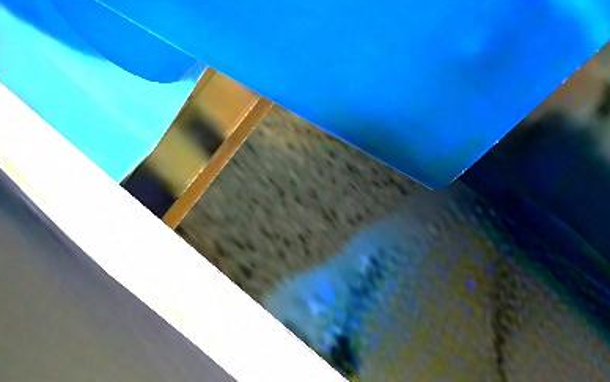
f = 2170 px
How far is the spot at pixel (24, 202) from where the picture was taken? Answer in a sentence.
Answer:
It's 0.391 meters away.
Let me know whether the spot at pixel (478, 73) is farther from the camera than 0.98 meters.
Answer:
no
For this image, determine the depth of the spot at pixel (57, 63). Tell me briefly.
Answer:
About 0.448 meters.
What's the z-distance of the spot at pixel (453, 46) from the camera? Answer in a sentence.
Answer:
That's 0.461 meters.
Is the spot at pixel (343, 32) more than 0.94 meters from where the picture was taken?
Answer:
no
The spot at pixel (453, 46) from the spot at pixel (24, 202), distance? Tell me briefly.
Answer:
~0.112 meters
